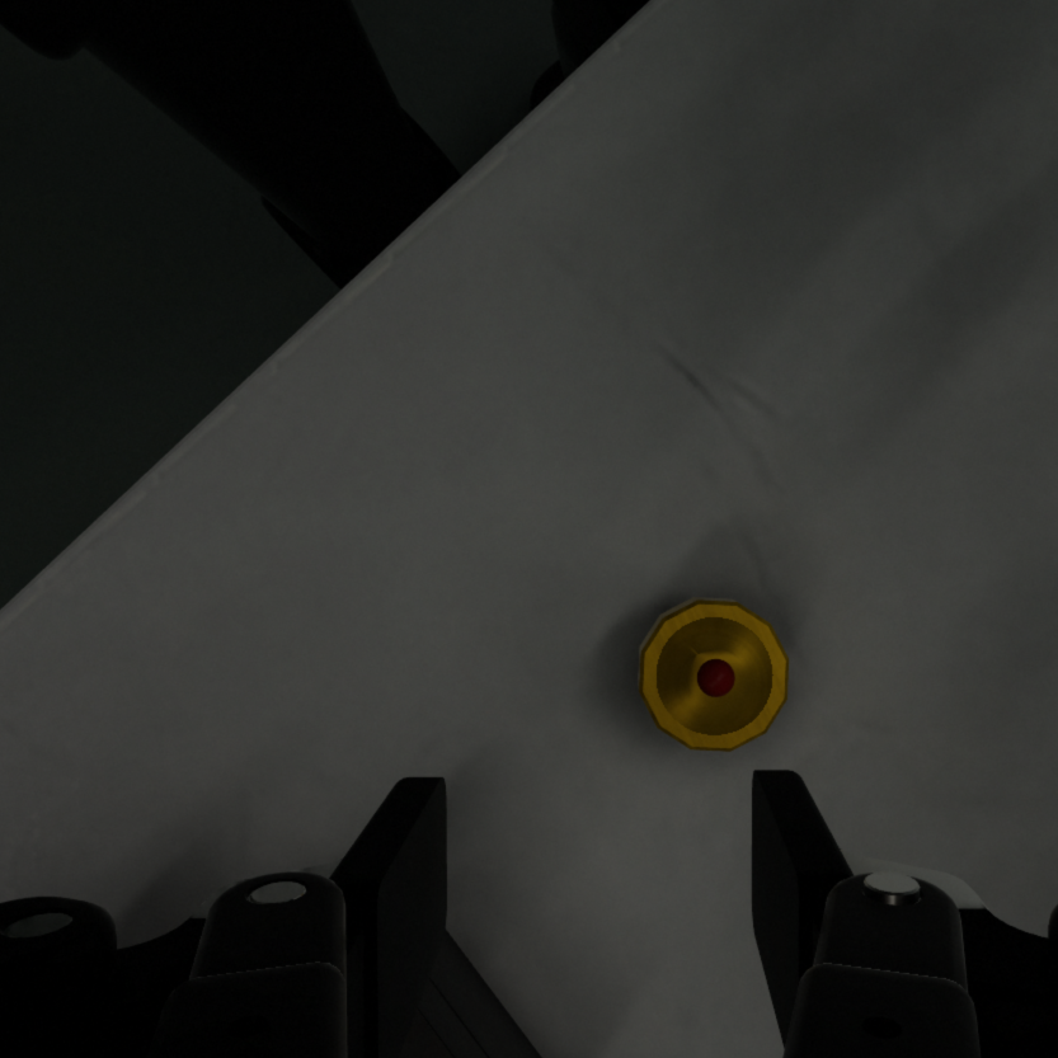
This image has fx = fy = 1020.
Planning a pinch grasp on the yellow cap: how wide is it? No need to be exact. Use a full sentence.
The width across the yellow cap works out to 3 cm.
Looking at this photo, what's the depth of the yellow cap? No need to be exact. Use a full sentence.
As far as I can tell, the yellow cap is 21 cm from the camera.
